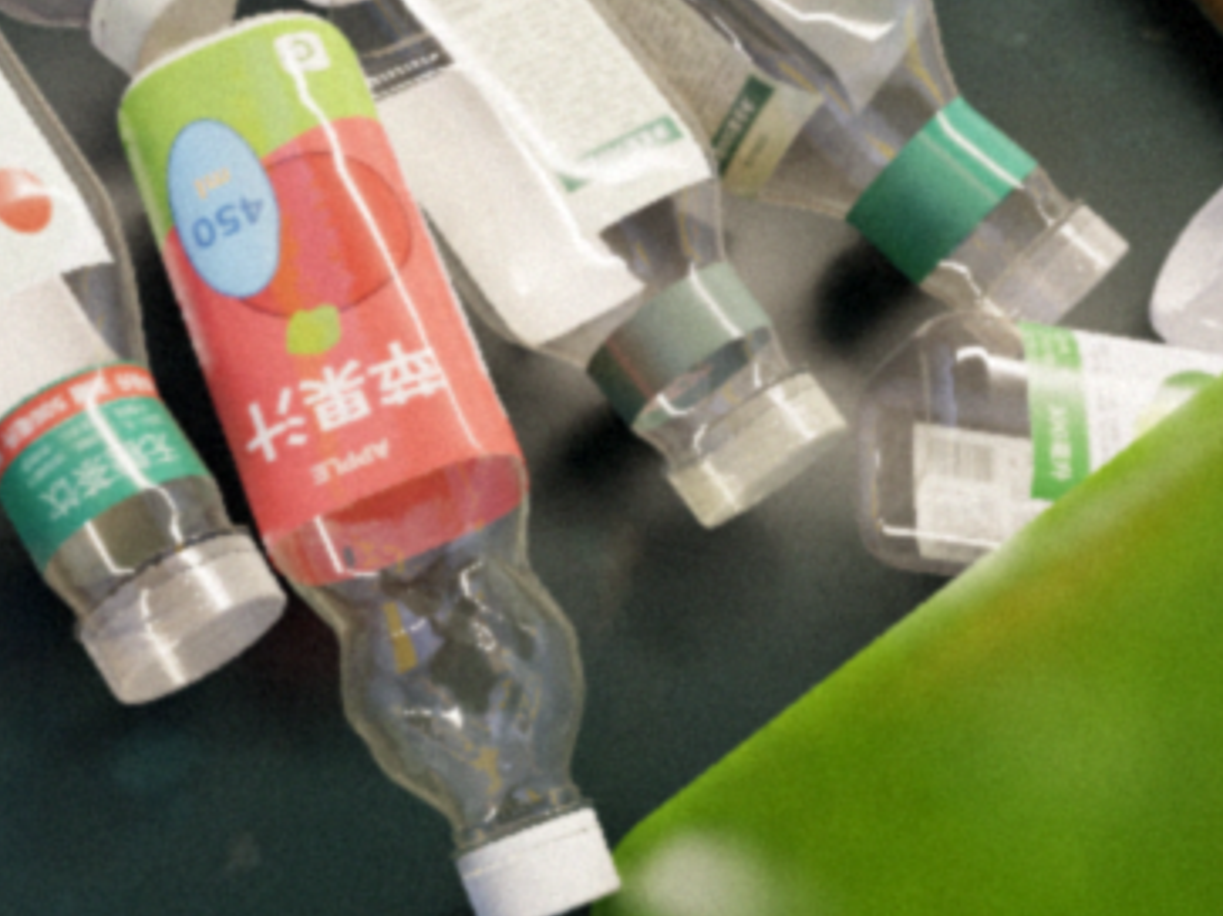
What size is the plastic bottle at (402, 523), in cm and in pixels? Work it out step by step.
Real size: about 18.4 cm
Edge pixels: (212, 34), (522, 831)
Size in the image = sqrt((522 - 212)^2 + (831 - 34)^2) = 855 px
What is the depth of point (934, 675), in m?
0.162
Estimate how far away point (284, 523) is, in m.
0.288
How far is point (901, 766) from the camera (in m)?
0.166
